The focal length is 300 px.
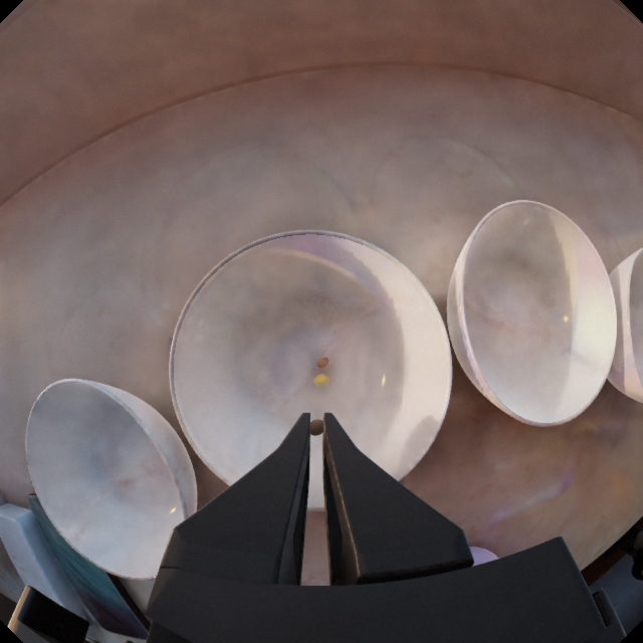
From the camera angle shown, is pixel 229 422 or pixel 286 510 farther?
pixel 229 422

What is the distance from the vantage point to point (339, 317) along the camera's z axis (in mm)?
169

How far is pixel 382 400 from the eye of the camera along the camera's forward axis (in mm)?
157

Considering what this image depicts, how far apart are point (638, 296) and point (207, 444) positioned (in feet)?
1.127

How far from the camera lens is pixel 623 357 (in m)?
0.124

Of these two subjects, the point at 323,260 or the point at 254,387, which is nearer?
the point at 323,260

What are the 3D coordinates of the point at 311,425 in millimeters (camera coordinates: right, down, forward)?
(-4, 39, 107)

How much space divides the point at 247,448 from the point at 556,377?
0.187 metres

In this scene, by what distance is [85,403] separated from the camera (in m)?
0.144

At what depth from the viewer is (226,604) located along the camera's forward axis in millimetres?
27

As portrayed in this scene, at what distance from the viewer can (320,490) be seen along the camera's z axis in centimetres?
12.2

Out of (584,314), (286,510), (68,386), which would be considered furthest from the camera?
(584,314)

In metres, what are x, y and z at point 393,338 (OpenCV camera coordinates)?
(0.038, 0.009, 0.155)

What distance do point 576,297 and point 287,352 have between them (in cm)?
19.0

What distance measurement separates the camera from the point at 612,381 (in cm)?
14.5

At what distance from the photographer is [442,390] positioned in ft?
0.386

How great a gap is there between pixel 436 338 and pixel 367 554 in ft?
0.331
